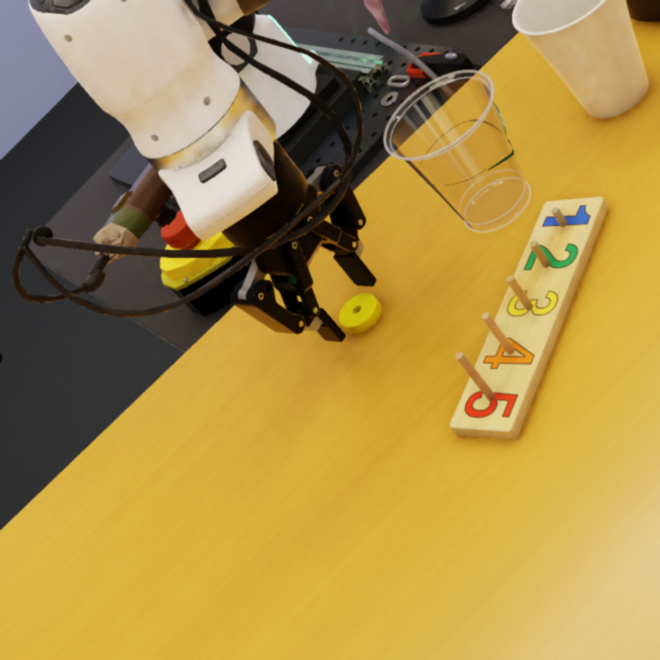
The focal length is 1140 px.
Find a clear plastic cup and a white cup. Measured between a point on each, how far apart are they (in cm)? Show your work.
Clear plastic cup: at (458, 107), depth ≈ 91.7 cm
White cup: at (604, 38), depth ≈ 86.8 cm
Offset across the image ≈ 11.4 cm
Depth offset = 91.7 - 86.8 = 4.9 cm
Straight-line distance = √(offset across the image² + depth offset²) = √(11.4² + 4.9²) = 12.4 cm
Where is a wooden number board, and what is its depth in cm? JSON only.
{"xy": [503, 356], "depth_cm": 81.0}
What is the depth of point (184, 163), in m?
0.779
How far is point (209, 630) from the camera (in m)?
0.815
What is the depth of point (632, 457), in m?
0.709
